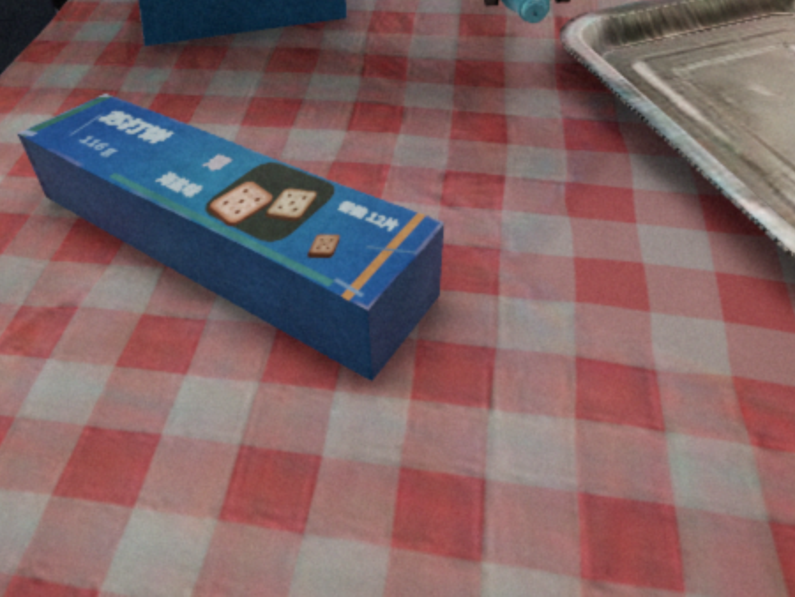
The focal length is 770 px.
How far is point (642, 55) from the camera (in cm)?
46.7
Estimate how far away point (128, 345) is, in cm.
33.4
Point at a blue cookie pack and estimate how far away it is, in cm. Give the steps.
Location: (163, 195)
Edges: (191, 280), (262, 154)
Size in the image = sqrt((262 - 191)^2 + (280 - 154)^2) = 145 px
True size: about 6.6 cm
Depth = focal length * true size / size in the image = 770 * 6.6 / 145 = 35.0 cm
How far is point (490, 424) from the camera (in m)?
0.291
